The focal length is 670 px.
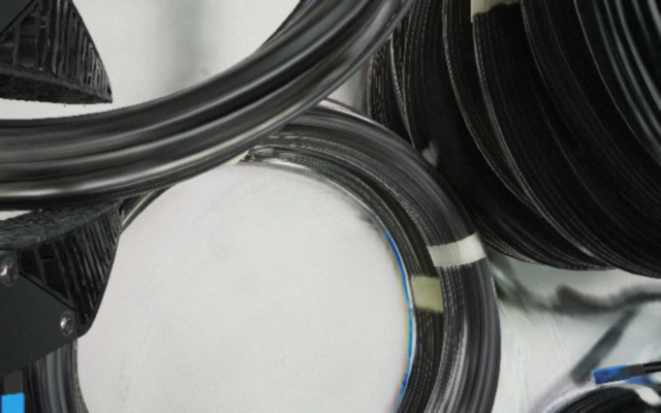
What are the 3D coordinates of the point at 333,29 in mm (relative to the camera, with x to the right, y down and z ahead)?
(1, -48, 181)

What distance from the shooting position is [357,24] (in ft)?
0.623

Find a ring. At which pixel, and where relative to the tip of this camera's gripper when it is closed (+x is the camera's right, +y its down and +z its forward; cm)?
(542,148), offset (16.6, -1.0, 10.6)

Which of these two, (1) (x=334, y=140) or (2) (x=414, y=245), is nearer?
(1) (x=334, y=140)

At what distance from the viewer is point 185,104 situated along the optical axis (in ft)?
0.548

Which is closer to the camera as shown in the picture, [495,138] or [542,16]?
[542,16]

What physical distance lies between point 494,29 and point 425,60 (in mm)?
81

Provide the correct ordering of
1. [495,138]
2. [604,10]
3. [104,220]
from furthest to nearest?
[495,138]
[604,10]
[104,220]

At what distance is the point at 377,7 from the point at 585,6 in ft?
0.362

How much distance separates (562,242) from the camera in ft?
1.269

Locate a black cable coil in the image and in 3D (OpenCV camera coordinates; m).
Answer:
(102, 170), at (-0.056, -0.009, 0.162)

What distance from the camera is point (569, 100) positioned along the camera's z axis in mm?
293

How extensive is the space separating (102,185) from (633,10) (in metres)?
0.192

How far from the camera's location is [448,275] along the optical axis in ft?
1.364

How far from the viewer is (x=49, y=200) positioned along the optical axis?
170mm

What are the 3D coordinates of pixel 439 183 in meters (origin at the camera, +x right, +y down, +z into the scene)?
(0.065, -0.014, 0.396)

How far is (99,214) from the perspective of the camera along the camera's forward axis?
0.172m

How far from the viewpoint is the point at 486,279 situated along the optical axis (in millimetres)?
398

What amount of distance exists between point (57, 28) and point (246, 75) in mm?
46
